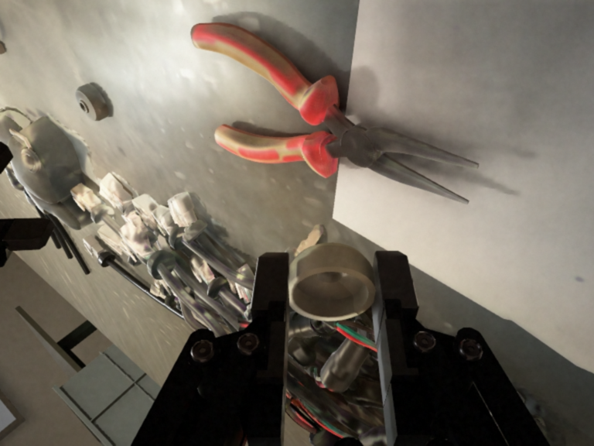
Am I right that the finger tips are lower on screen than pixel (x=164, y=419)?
No.
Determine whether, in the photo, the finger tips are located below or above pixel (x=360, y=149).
In the photo, the finger tips are below pixel (x=360, y=149).
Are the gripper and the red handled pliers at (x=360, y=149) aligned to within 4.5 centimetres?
yes
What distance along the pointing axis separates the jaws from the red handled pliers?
8.3 centimetres from the fingertips.
